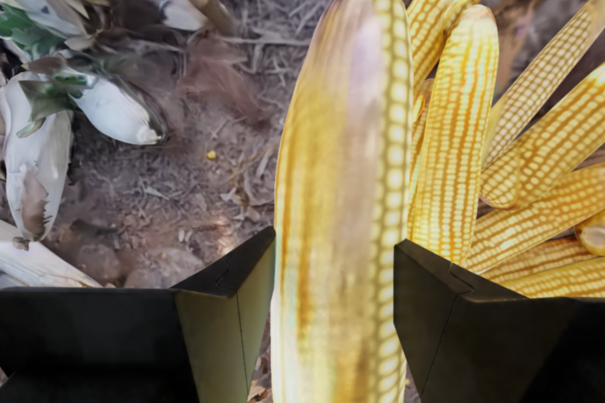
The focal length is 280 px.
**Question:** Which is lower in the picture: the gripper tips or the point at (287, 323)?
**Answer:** the point at (287, 323)

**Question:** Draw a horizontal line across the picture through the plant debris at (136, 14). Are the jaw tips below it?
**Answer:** yes

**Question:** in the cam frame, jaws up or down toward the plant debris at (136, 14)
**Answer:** up

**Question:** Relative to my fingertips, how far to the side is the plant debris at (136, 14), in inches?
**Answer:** left: 7.1 inches

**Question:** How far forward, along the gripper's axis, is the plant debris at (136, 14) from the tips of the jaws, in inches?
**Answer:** approximately 10.0 inches

